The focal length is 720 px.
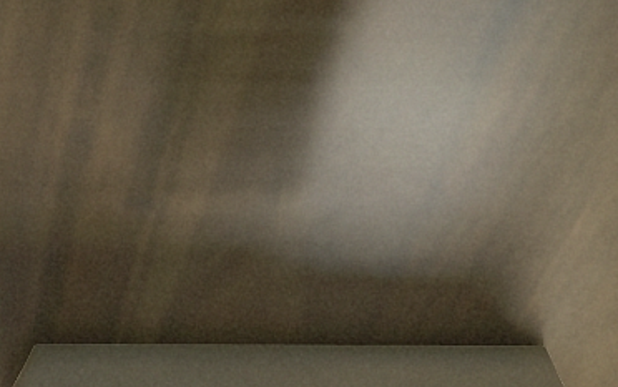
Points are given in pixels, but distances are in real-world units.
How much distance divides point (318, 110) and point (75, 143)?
4.5cm

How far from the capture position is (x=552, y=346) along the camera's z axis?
154mm

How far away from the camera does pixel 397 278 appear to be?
146mm

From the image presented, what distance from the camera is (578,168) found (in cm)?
13.6

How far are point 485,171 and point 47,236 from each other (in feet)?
0.282

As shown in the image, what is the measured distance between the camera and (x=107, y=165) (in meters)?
0.134

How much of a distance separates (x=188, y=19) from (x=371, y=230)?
0.052 meters

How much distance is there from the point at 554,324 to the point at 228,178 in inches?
2.96

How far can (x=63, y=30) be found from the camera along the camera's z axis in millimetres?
123

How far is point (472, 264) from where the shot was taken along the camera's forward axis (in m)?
0.145

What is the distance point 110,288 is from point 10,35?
5.3 cm

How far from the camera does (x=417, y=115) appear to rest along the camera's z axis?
0.429 feet

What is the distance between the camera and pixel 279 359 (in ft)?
0.481

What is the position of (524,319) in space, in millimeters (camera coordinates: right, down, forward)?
(45, 27, 151)

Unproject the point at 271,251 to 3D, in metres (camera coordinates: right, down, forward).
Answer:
(-0.007, 0.012, 0.143)

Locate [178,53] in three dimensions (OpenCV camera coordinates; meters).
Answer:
(-0.023, -0.024, 0.125)

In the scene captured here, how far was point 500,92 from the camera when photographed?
0.424 feet
